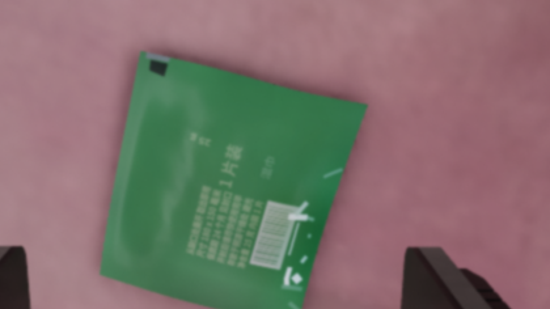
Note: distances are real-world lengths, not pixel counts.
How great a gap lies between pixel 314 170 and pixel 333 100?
0.027 m

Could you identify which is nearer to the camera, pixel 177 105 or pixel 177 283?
pixel 177 105

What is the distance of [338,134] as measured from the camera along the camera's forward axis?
0.242m

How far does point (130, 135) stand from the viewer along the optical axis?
243mm

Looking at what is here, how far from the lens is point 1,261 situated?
0.129m

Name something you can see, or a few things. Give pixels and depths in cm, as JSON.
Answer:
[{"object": "green flat packet", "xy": [225, 206], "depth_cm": 24.5}]

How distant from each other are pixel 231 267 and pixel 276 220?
0.088ft

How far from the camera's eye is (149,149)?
0.243m

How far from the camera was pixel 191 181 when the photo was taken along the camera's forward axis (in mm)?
242

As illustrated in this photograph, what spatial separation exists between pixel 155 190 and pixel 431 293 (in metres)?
0.141

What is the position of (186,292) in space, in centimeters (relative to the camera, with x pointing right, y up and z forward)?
(-3.6, -5.6, 25.9)

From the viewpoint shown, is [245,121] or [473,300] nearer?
[473,300]

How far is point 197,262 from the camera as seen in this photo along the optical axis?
25.2cm

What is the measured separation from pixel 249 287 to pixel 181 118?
73 mm

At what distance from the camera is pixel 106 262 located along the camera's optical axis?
25.6 centimetres

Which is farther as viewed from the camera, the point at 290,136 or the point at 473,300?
the point at 290,136

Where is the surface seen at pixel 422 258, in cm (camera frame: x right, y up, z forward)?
(3.1, -2.2, 13.6)

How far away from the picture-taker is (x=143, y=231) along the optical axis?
25.0 centimetres
